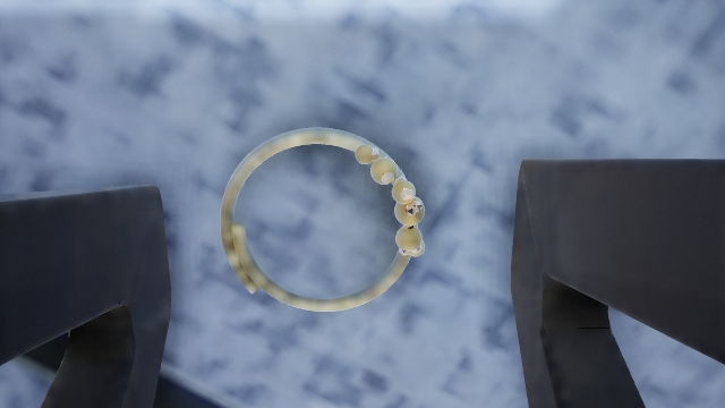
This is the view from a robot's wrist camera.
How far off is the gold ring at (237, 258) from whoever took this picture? 9.7 cm
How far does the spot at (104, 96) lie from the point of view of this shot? 9.2 cm
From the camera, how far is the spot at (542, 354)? 7.4 cm
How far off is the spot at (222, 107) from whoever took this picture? 9.2 cm
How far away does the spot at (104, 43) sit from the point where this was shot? 9.0 cm
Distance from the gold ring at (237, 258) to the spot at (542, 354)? 3.8 cm
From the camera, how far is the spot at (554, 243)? 6.9 cm
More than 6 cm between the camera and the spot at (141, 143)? Yes
